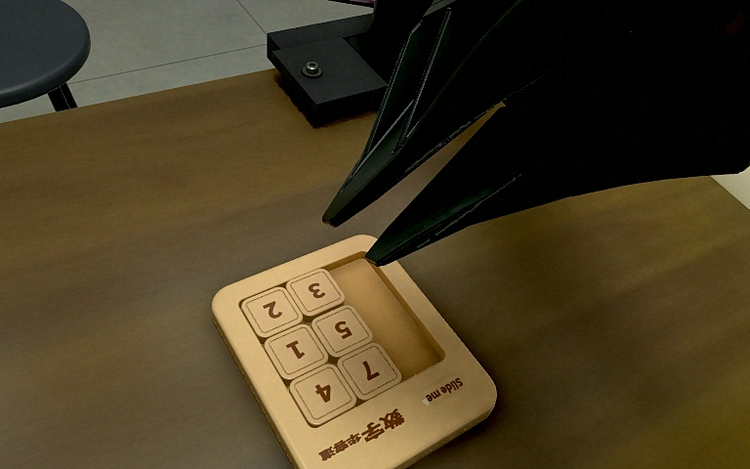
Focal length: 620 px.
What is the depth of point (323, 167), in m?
0.447
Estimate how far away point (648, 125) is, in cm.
15.6
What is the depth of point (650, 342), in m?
0.383
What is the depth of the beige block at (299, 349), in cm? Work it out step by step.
Physical size ~ 2.8 cm
Opposite edges: (273, 365), (318, 339)
Apparent size = sqrt((318 - 273)**2 + (365 - 339)**2) = 52 px
Depth = focal length * physical size / apparent size = 620 * 2.8 / 52 = 33.4 cm
